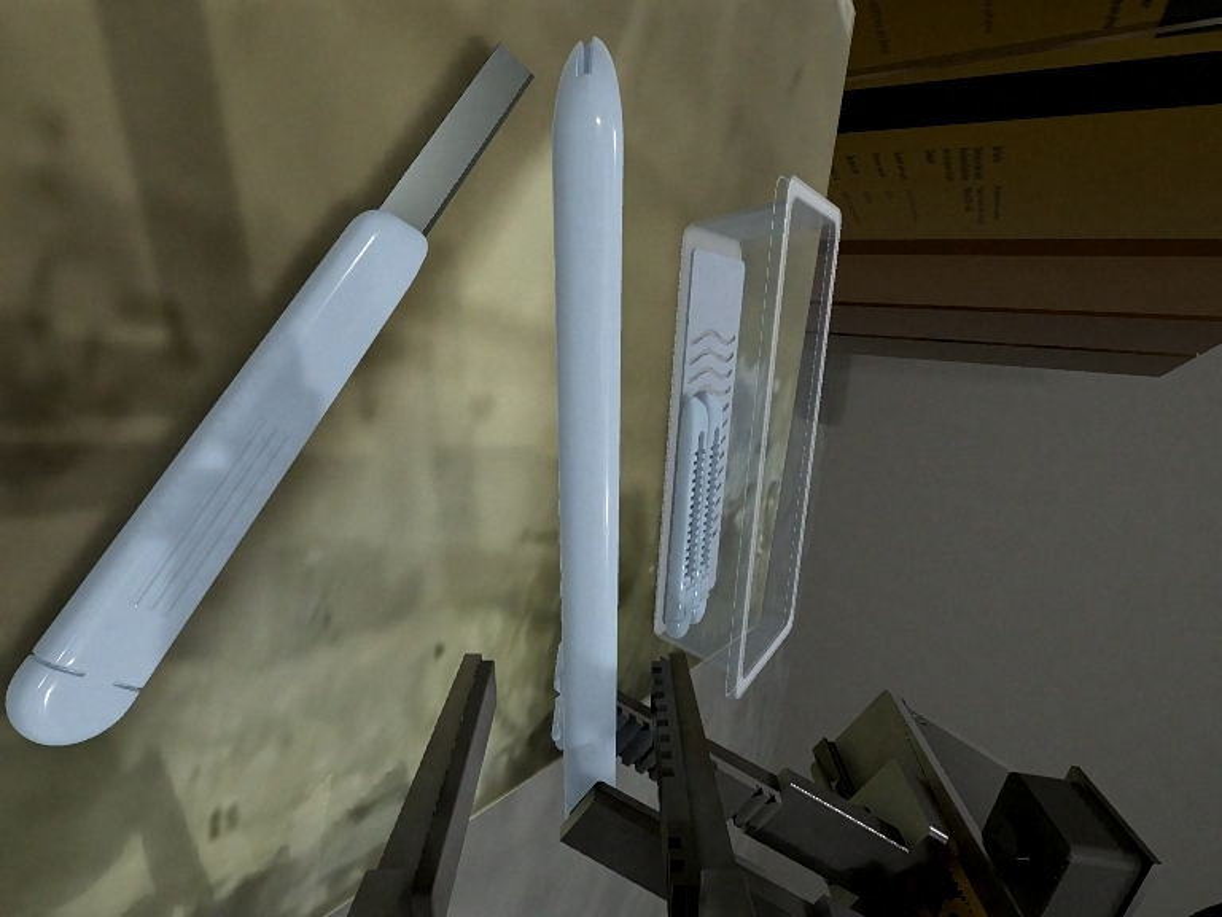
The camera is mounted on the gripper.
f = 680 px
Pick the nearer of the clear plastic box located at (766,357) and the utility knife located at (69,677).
The utility knife.
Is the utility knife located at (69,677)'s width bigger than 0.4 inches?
Yes.
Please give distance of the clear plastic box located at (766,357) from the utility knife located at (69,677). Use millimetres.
About 304 millimetres.
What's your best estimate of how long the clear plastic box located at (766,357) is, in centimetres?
About 26.2 centimetres.
